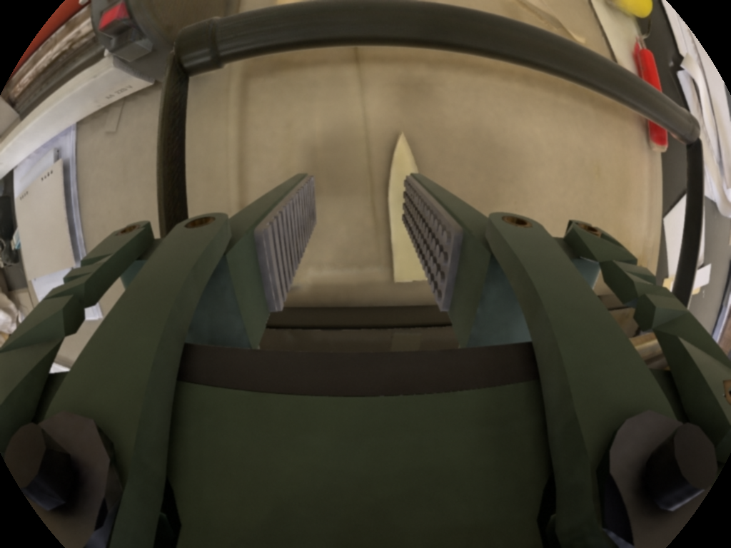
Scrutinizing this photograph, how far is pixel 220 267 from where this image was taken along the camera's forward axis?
4.3 cm

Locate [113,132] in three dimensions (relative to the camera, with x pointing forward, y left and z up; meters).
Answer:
(0.149, 0.217, 0.122)

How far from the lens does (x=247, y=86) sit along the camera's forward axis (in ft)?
0.491

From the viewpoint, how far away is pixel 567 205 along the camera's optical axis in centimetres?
17.6

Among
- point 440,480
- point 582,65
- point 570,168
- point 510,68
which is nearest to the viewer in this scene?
point 440,480

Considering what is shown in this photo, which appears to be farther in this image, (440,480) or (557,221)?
(557,221)

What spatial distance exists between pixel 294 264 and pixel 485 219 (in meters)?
0.054

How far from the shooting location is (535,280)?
27mm

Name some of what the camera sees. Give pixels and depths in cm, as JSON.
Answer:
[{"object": "black manual press machine", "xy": [519, 45], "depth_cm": 8.4}]

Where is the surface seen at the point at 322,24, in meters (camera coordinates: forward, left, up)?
(0.082, 0.018, 0.102)

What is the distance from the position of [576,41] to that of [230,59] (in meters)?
0.272

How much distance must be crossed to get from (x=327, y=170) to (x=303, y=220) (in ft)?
0.288

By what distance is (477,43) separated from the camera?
0.087m

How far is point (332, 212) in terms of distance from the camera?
6.93 inches

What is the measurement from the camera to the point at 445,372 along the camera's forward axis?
0.023m

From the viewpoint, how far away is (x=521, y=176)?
0.170m

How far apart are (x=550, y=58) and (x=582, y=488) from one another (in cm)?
15.9

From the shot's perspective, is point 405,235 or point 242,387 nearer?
point 242,387
